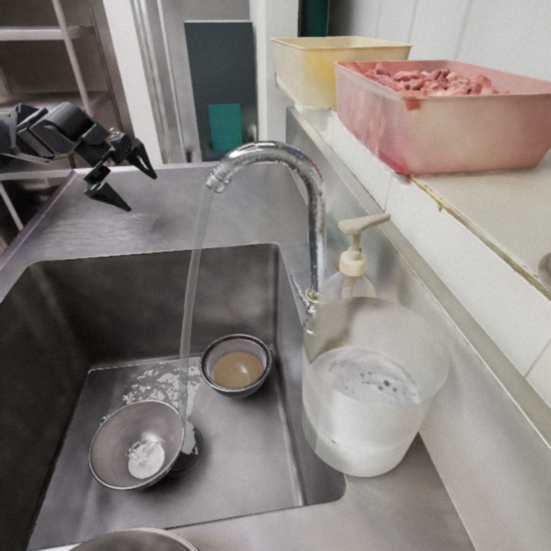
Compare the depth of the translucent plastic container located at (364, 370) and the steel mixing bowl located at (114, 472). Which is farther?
It's the steel mixing bowl.
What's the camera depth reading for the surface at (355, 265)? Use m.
It's 0.403 meters away.
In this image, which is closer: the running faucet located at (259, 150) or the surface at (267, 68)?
The running faucet located at (259, 150) is in front.
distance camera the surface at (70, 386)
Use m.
0.819 meters, roughly.
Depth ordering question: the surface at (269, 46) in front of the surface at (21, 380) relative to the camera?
no
